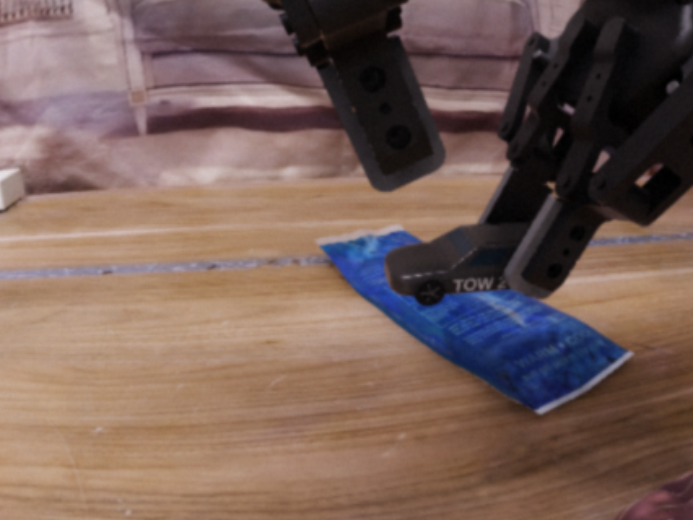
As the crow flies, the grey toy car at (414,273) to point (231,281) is 31.7 cm.
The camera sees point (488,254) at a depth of 18.6 cm.
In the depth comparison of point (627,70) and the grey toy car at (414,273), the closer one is point (627,70).
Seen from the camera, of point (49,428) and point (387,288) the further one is point (387,288).
